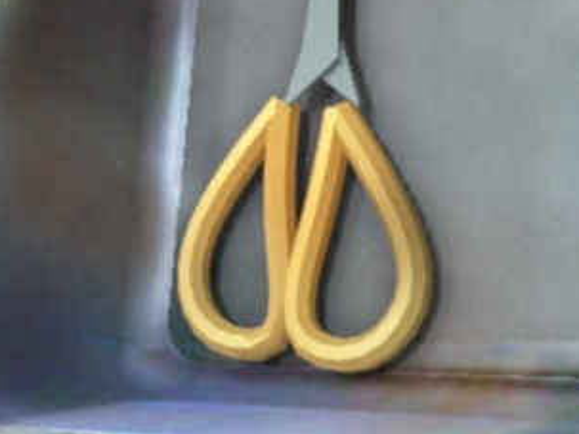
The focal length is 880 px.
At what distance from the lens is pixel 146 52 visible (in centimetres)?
28.1

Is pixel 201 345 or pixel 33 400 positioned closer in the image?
pixel 33 400

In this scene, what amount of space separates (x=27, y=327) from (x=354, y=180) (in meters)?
0.096

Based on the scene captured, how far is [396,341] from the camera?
0.218m

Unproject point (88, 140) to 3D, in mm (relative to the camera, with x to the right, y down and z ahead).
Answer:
(-57, -22, 261)

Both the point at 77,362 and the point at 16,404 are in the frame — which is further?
the point at 77,362

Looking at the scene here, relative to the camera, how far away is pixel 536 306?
210mm

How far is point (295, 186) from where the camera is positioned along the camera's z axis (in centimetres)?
25.3

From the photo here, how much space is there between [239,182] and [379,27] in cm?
5.9

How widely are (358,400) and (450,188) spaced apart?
0.197 ft

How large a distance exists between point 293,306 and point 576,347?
7.4 cm

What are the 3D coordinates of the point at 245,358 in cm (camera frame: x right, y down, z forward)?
(-1.2, 3.9, 23.9)

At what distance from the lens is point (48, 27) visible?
0.835ft

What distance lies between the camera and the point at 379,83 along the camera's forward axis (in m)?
0.247

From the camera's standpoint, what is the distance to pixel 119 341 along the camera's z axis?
262 millimetres

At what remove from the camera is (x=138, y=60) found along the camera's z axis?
0.913 ft

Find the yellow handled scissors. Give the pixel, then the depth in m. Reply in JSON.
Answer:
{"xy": [270, 142], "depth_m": 0.249}

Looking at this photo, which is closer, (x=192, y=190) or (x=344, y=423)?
(x=344, y=423)
